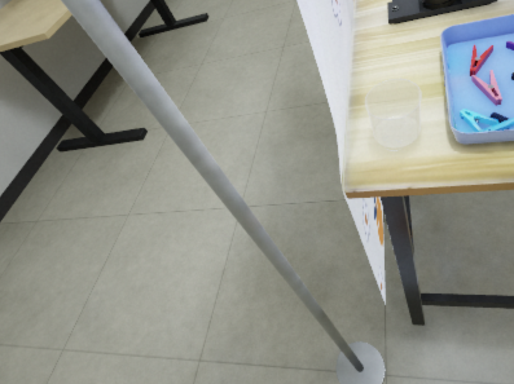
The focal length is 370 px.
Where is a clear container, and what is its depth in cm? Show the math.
Position in the image: (394, 111)
Opposite edges: (393, 79), (393, 148)
Apparent span = 148 - 79 = 69 px
Real span ~ 10.6 cm
Distance from the camera = focal length * real span / apparent span = 370 * 10.6 / 69 = 56.8 cm
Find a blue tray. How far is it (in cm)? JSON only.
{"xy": [465, 38], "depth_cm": 67.7}
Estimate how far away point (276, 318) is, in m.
1.23
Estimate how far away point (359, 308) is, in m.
1.17
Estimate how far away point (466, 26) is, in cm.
66.3
